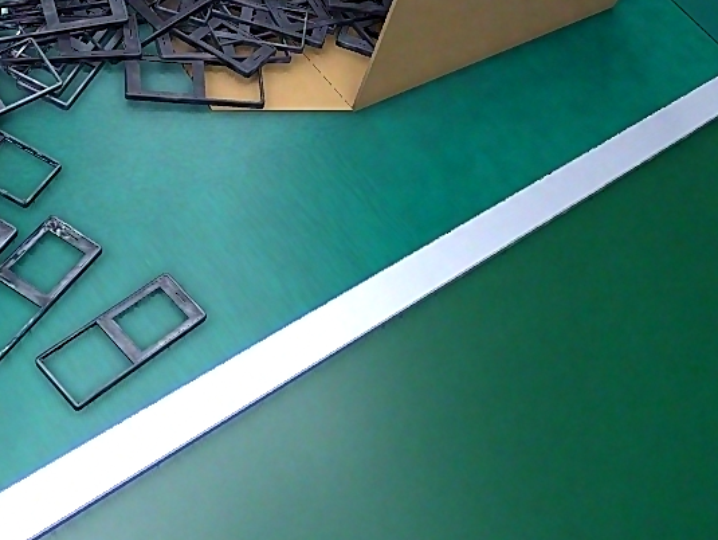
Tell me how far into the scene point column 507, row 426 sits, measured from the camera. Measure in centimeters.
74.8 centimetres

What is the distance between the camera and point column 305, row 476 (centimeters)?
67.9 centimetres

If you measured from the camera, how much farther would point column 187, row 126 be than point column 82, row 376 (centimeters)?
14.7 centimetres

Give the depth of point column 357, row 148 relative to the camera. Measure in centimeters.
85.7 centimetres

